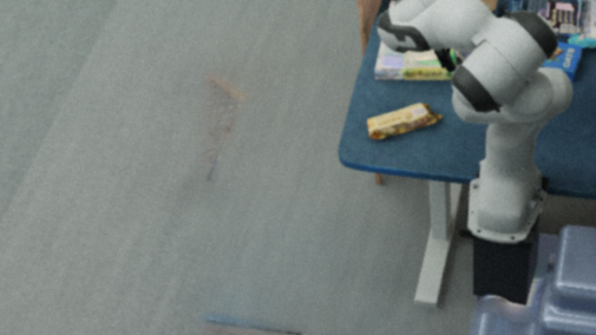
- what's the gap in depth from pixel 483,31 to pixel 369,162
- 0.71 m
- Could you estimate how far the gold snack packet near 379,131 is from the camera?
- 2.85 m
- I want to know how far pixel 447,143 is from the gold snack packet near 379,131.
- 0.18 m
- Give me the depth of pixel 534,329.
- 2.84 m
- Where along the depth axis is pixel 447,143, counting from the camera?
- 2.83 m
- Is the distance from the camera to pixel 444,177 smaller than the distance from the camera to pixel 433,262? Reply YES or NO.
- YES
